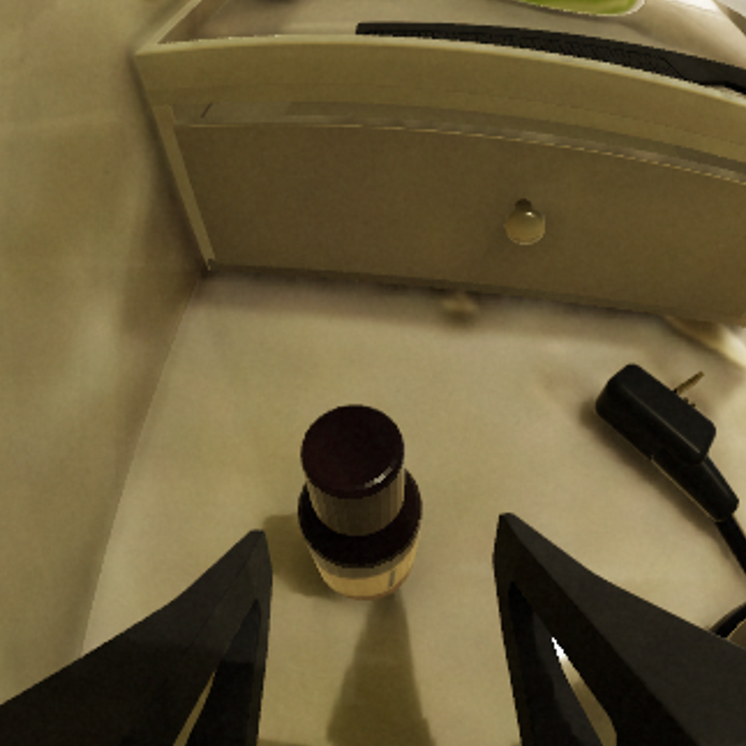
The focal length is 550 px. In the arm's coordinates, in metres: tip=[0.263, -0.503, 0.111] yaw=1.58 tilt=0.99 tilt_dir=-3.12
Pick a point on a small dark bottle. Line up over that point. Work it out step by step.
Small dark bottle: pixel (361, 557)
Going straight down, the gripper lands at: (382, 563)
Error right in the image ~ -0.005 m
Error up in the image ~ 0.000 m
Image right, in the arm's axes = (cos(yaw), sin(yaw)) = (cos(1.58), sin(1.58)) = (-0.009, 1.000)
Image up, in the arm's axes = (-sin(yaw), cos(yaw)) = (-1.000, -0.009)
Move = error right * image right + error up * image up = -0.005 * (-0.009, 1.000) + 0.000 * (-1.000, -0.009) = (0.000, -0.005) m
Goal = tip + move = (0.263, -0.503) + (0.000, -0.005) = (0.263, -0.508) m
Distance to move = sqrt(0.000**2 + (-0.005)**2) = 0.005 m
Lined up before moving (within 0.02 m)? 0.005 < 0.02, so yes
